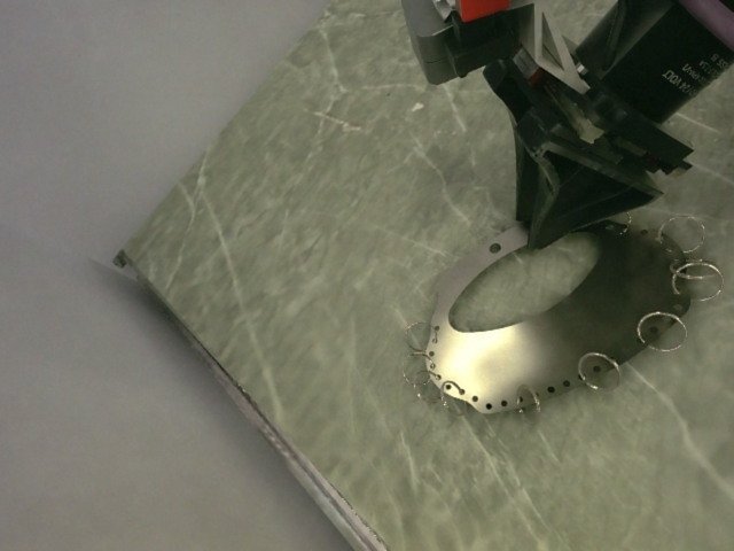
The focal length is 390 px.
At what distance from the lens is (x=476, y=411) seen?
262mm

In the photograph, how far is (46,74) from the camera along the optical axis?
408mm

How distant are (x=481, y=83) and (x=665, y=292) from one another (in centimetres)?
26.3

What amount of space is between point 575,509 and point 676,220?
0.640 ft

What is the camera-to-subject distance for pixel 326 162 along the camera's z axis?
0.43m

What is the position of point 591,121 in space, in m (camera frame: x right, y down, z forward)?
(0.092, -0.063, 0.161)

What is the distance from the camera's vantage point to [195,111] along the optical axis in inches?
20.75

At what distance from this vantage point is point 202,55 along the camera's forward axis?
0.50m

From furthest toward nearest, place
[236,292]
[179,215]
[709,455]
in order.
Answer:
[179,215] → [236,292] → [709,455]

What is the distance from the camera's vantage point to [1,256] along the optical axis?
33.3 cm

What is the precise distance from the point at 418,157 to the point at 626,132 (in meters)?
0.22

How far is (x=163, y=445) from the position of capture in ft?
0.81

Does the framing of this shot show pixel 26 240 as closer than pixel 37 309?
No

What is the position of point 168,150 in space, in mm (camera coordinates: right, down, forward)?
(-265, -166, 523)

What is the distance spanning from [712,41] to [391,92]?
32.2 centimetres

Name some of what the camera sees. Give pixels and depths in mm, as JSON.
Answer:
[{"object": "keyring plate", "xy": [568, 350], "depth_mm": 242}]

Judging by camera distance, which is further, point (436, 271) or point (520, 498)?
point (436, 271)

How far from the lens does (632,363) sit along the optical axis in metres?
0.24
